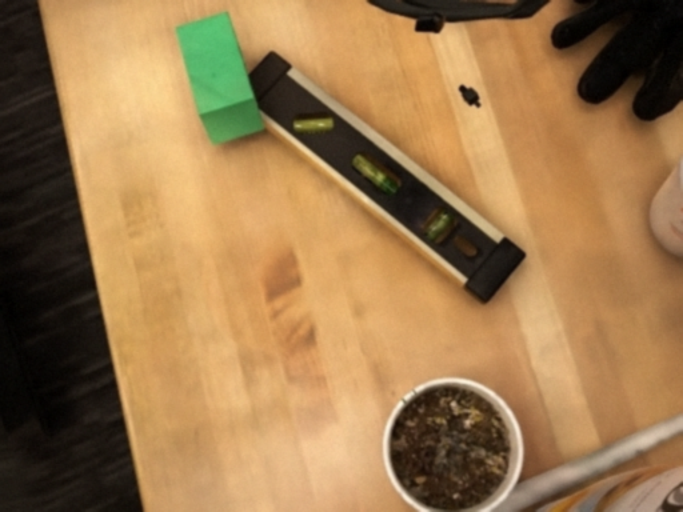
What's the depth of the green block at [231, 96] in this frame? Report lengths in centimetres. Format: JSON
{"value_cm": 56.1}
Given 100 cm, is the black torpedo level at [340, 130] nearer the camera than that? Format: JSON
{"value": true}
How much distance separates the camera from the point at [64, 114]? Report lengths in centimetres. Format: JSON
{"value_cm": 61.7}
Is the point at [480, 370] less than 40 cm from the camera? Format: JSON
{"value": false}
Quick one: depth of the point at [258, 207]? Report lengths in centimetres. Format: JSON
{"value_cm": 60.1}
What's the as-the-crow-flies distance from the black torpedo level at [340, 130] to the green block at [231, 96]? Report lengths in centimetres. Format: JSON
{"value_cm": 7.9}
How far are the point at [131, 406] and the point at [566, 326] from each other? Report lengths in centimetres. Format: JSON
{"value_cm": 28.8}
